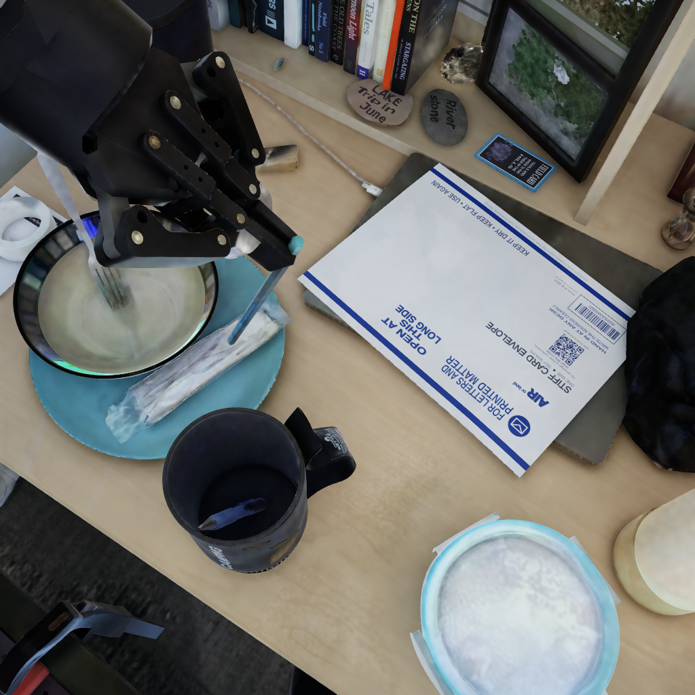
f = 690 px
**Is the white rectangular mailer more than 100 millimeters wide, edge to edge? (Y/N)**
Y

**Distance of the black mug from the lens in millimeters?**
About 603 millimeters

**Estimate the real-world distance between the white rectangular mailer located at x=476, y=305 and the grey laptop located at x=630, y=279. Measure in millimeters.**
About 187 millimeters

